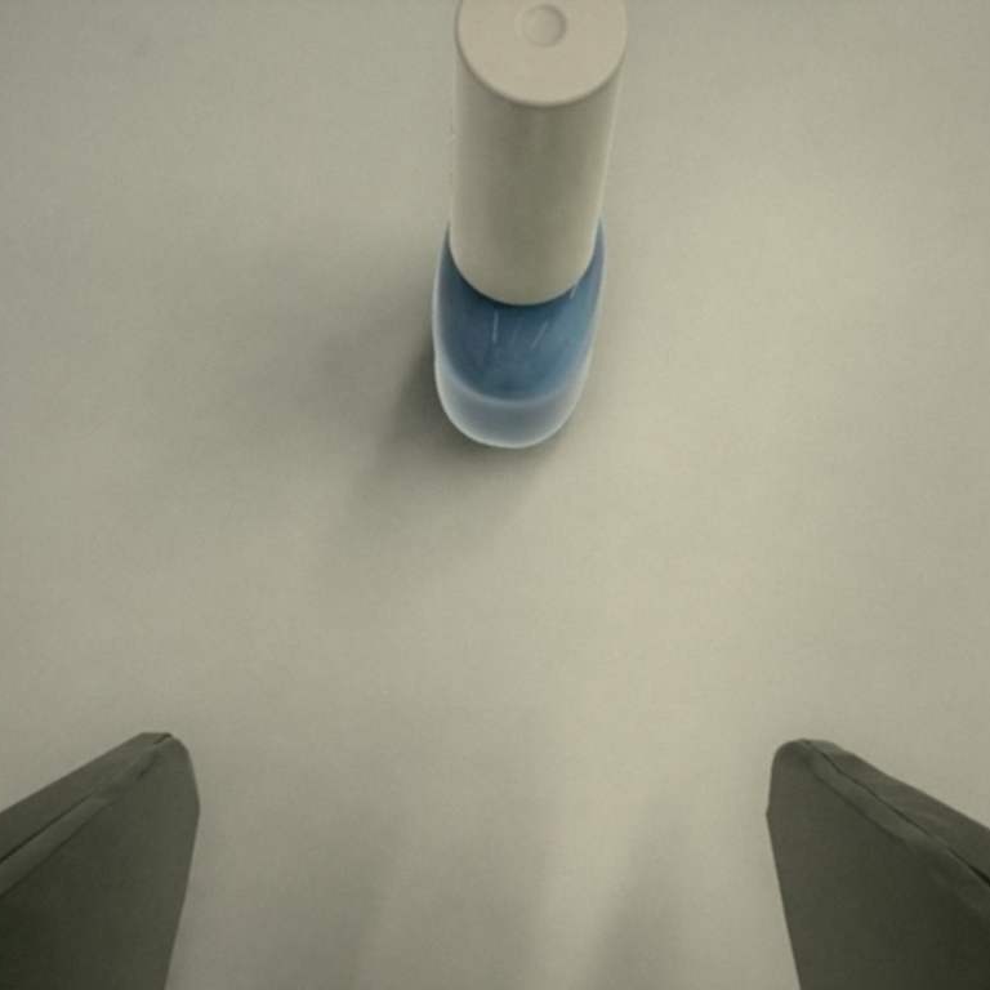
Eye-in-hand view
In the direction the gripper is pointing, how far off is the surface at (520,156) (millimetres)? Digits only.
30

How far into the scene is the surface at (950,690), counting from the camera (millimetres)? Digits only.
193

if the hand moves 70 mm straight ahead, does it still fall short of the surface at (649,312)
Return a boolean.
true

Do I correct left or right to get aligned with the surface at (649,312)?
right

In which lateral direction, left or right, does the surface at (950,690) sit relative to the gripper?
right

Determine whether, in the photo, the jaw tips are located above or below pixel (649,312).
below

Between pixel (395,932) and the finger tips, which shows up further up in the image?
the finger tips

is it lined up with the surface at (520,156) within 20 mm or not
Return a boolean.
false

